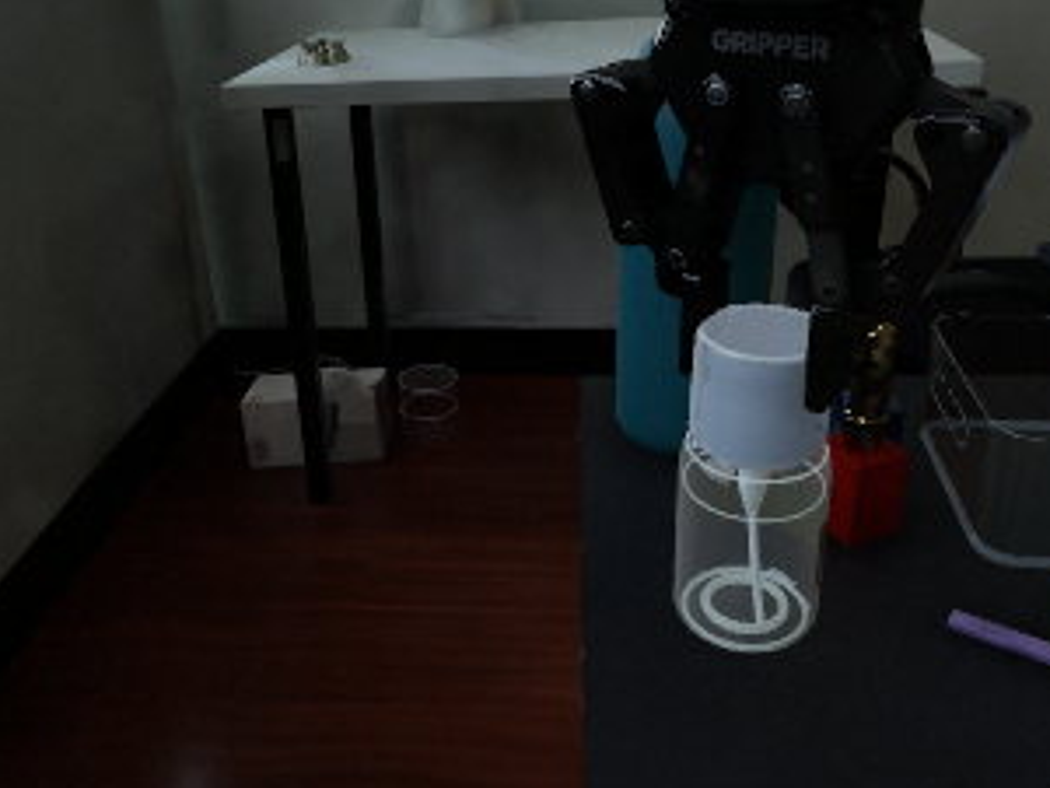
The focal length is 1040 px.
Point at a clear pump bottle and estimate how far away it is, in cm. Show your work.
Position in the image: (764, 443)
Opposite edges: (743, 650), (767, 304)
Apparent size = sqrt((767 - 743)^2 + (650 - 304)^2) = 347 px
Physical size ≈ 12.2 cm
Depth = focal length * physical size / apparent size = 1040 * 12.2 / 347 = 36.6 cm
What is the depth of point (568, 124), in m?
2.041
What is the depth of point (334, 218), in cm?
215.7
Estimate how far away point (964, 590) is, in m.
0.436
